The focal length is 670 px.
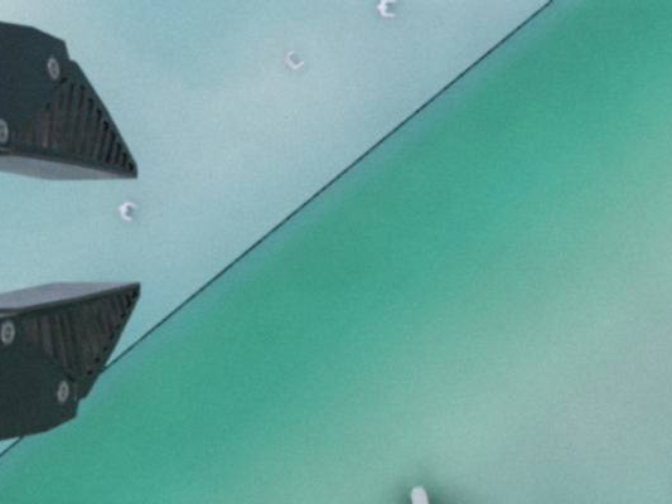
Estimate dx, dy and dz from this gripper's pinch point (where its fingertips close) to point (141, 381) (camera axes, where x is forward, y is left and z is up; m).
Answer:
(0.065, 0.005, -0.058)

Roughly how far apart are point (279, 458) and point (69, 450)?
0.08 metres

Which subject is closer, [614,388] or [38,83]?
[38,83]

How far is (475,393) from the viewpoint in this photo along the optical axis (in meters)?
0.27

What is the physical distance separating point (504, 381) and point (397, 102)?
12.0 centimetres

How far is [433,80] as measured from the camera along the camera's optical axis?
26.1 cm

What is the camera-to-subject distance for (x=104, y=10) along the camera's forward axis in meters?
0.26

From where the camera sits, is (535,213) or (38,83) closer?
(38,83)

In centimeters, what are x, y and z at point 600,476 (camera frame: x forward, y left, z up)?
(27.6, -10.9, -9.3)

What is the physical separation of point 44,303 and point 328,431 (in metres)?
0.15

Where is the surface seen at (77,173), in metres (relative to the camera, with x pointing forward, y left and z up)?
(0.184, 0.070, 0.021)

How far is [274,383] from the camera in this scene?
270mm

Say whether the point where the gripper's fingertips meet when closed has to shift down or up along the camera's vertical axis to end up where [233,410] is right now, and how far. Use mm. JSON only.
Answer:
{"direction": "down", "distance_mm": 70}

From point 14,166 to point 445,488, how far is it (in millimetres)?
202

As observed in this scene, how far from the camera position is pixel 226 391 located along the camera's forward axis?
0.27m

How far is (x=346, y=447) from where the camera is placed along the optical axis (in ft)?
0.90

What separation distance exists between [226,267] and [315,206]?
0.04m

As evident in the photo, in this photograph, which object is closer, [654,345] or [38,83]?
[38,83]

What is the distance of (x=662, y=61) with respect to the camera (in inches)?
10.42

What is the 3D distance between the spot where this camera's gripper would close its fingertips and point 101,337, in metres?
0.04

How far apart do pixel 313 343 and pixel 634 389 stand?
133 millimetres

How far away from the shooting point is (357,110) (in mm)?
262

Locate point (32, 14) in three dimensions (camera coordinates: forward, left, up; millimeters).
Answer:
(257, 116, 90)

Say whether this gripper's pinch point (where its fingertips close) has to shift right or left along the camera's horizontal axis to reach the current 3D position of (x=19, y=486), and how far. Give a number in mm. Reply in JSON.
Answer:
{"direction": "left", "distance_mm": 54}

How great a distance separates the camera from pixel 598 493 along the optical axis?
0.28 m
